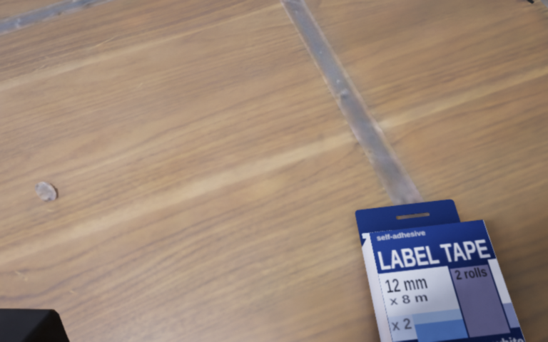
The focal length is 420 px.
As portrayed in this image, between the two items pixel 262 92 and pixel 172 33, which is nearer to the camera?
pixel 262 92

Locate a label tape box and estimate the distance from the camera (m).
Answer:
(412, 260), 0.271 m

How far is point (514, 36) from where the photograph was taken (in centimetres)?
39.7

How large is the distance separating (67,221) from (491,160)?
0.347 metres

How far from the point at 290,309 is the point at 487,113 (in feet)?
0.776

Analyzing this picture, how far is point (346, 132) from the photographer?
360 millimetres

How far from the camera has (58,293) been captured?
0.311m

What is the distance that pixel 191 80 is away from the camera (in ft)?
1.295

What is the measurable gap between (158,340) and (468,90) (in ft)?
1.073

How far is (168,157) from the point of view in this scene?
35.8 centimetres

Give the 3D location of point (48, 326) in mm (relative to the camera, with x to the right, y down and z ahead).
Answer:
(-27, 18, 49)

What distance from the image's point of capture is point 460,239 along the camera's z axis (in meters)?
0.276

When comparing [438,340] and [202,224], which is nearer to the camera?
[438,340]

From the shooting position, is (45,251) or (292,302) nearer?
(292,302)

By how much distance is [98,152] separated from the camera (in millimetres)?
364

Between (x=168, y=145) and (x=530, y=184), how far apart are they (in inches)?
11.73

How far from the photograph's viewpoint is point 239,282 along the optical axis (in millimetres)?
307

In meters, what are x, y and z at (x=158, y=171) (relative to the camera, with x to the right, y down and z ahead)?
(-0.098, 0.000, 0.353)
